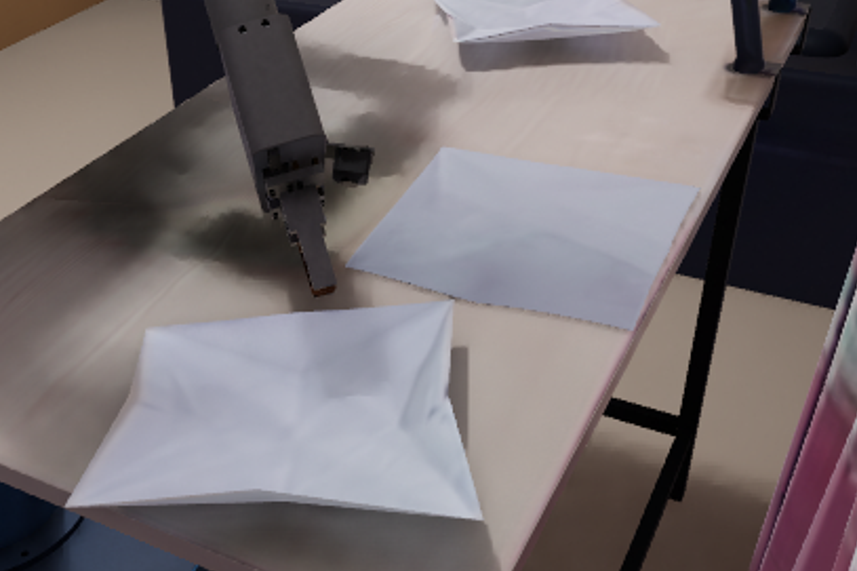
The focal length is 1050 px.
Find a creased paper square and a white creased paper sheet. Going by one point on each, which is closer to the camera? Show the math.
Creased paper square: pixel (571, 9), depth ≈ 117.2 cm
White creased paper sheet: pixel (588, 245), depth ≈ 77.0 cm
Comparison: 77.0 < 117.2
Closer to the camera: white creased paper sheet
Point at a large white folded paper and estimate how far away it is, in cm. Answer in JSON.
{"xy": [344, 378], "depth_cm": 64.7}
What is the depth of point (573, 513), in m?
1.546
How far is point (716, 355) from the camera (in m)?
1.839
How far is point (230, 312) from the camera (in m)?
0.726
